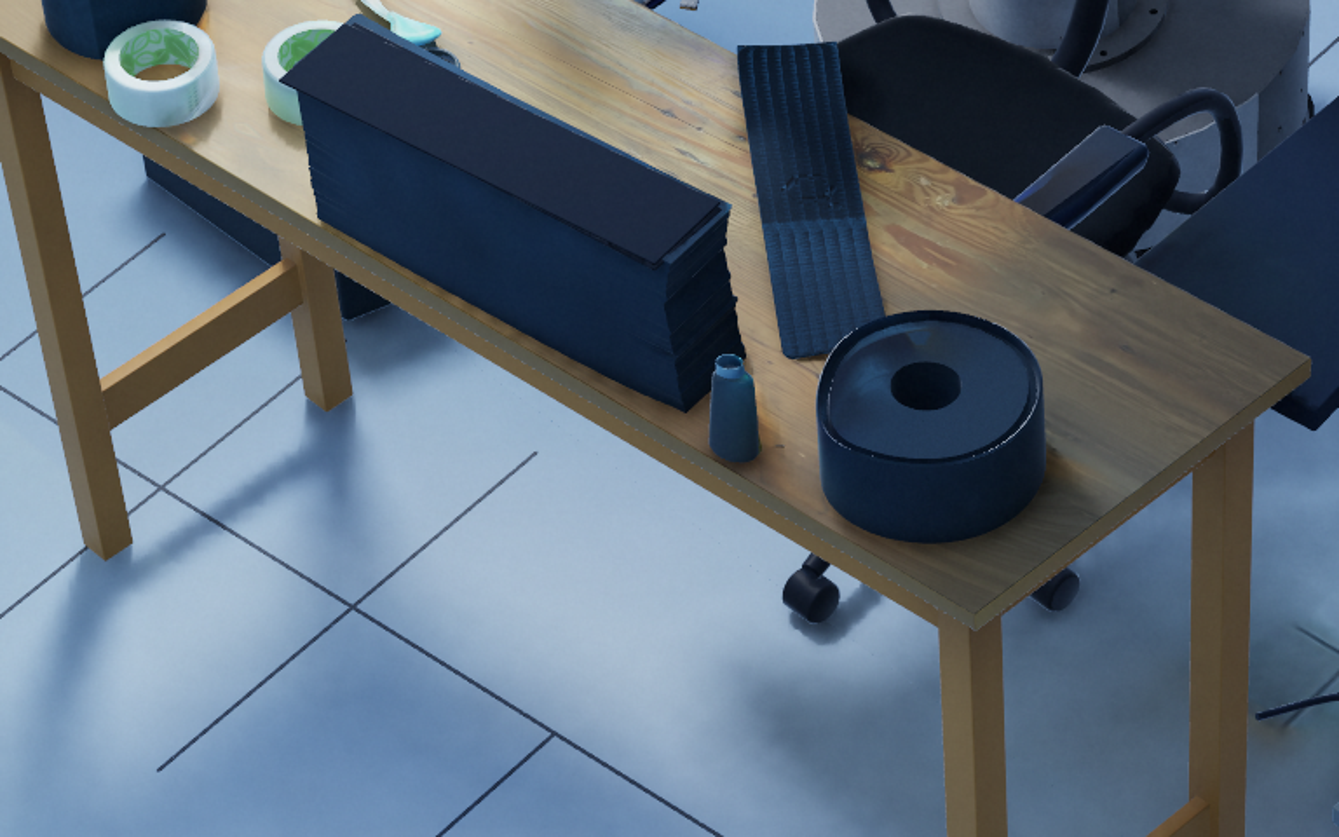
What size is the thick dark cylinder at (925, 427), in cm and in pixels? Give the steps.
Real span ≈ 19.3 cm
Opposite edges: (818, 427), (1044, 427)
Span in pixels = 1044 - 818 = 226 px
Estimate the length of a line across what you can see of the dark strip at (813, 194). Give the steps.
Real span ≈ 9.5 cm
Opposite edges: (758, 203), (859, 187)
Span in pixels = sqrt((859 - 758)^2 + (203 - 187)^2) = 102 px
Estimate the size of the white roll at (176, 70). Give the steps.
Real span ≈ 10.5 cm
Opposite edges: (106, 81), (217, 65)
Span in pixels = sqrt((217 - 106)^2 + (81 - 65)^2) = 112 px
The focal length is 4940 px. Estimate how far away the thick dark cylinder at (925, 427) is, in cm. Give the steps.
Distance = focal length * real span / span in pixels = 4940 * 19.3 / 226 = 421.9 cm
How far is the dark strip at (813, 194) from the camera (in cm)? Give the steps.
Distance = focal length * real span / span in pixels = 4940 * 9.5 / 102 = 460.1 cm
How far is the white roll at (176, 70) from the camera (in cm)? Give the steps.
Distance = focal length * real span / span in pixels = 4940 * 10.5 / 112 = 463.1 cm
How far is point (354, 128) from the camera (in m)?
4.421
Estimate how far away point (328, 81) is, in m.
4.410
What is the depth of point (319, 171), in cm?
451.0
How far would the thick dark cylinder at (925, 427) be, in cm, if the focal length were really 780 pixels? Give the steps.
Distance = focal length * real span / span in pixels = 780 * 19.3 / 226 = 66.6 cm
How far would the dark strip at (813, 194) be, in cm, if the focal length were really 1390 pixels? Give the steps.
Distance = focal length * real span / span in pixels = 1390 * 9.5 / 102 = 129.5 cm
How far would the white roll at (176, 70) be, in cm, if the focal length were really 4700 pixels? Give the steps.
Distance = focal length * real span / span in pixels = 4700 * 10.5 / 112 = 440.6 cm
